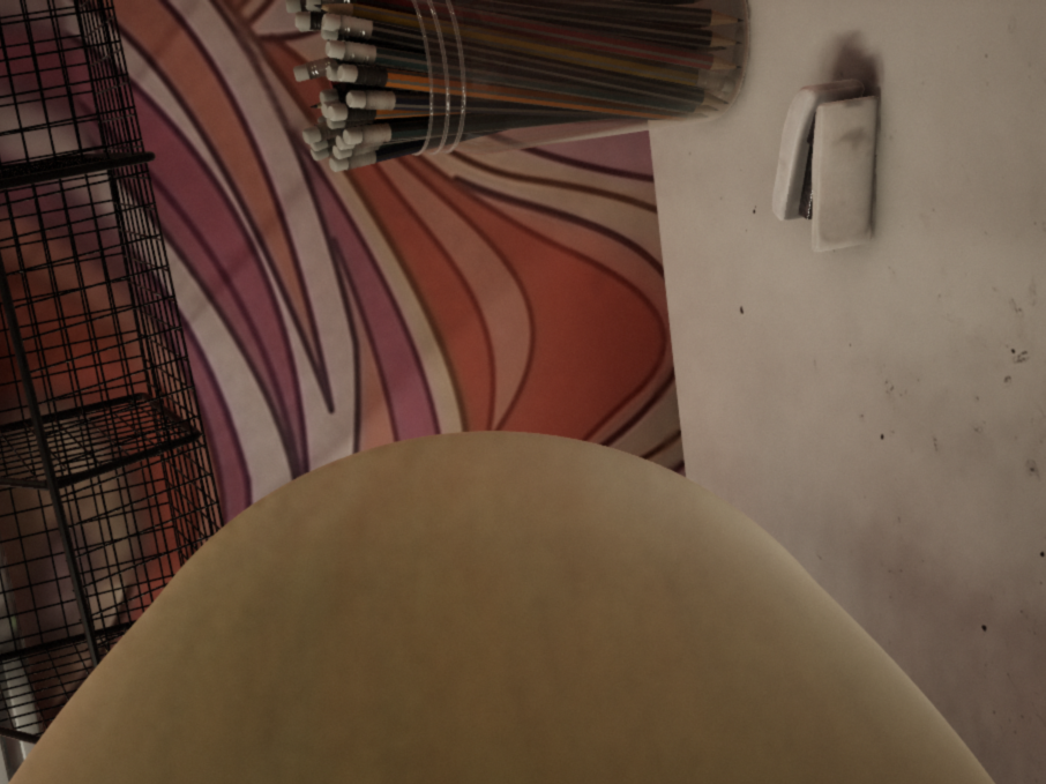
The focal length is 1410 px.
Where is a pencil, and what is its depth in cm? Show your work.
Pixel: (381, 17)
Opposite edges: (323, 4), (420, 23)
Span in the image = √((420 - 323)² + (23 - 4)²) = 99 px
Physical span ≈ 3.9 cm
Depth = focal length × physical span / span in the image = 1410 × 3.9 / 99 = 55.5 cm
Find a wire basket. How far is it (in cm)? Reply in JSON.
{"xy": [22, 177], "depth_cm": 52.2}
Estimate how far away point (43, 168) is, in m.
0.586
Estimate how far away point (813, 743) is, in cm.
6.9
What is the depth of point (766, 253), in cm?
62.5
